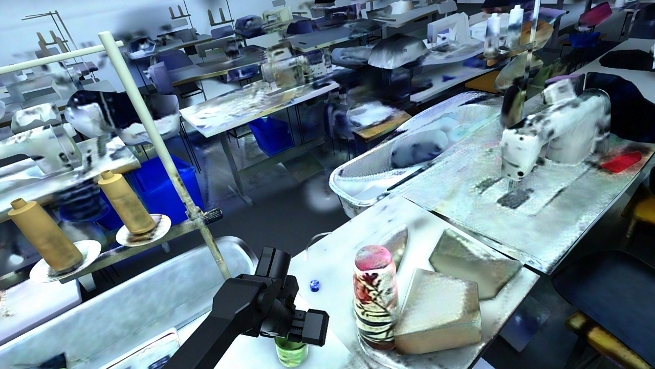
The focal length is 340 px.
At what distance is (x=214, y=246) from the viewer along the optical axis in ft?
2.422

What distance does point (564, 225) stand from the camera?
3.123 feet

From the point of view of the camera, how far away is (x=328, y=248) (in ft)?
3.297

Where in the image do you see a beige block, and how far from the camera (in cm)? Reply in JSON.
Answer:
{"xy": [429, 320], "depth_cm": 68.5}

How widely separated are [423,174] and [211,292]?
86.3 cm

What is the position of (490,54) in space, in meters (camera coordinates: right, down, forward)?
(0.595, -0.474, 1.241)

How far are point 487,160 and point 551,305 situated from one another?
794mm

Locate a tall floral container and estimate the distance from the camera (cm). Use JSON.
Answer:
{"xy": [367, 302], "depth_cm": 62.9}

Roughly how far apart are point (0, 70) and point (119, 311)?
82.0 cm

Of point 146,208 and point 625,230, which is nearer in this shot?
point 625,230

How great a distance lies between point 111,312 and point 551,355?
1.604 metres

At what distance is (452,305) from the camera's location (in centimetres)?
71.6

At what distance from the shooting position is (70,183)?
1.638m

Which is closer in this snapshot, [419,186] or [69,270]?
[69,270]

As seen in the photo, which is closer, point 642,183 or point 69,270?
point 69,270

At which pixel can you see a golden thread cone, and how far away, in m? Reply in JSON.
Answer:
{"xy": [122, 196], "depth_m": 0.584}

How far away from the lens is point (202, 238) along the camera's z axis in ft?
7.382

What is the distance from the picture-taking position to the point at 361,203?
1.215 meters

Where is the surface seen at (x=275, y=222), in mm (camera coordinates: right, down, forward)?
(-353, 256, 2285)

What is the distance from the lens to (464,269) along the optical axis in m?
0.861

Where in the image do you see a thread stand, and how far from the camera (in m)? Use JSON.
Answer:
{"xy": [128, 242], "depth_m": 0.633}
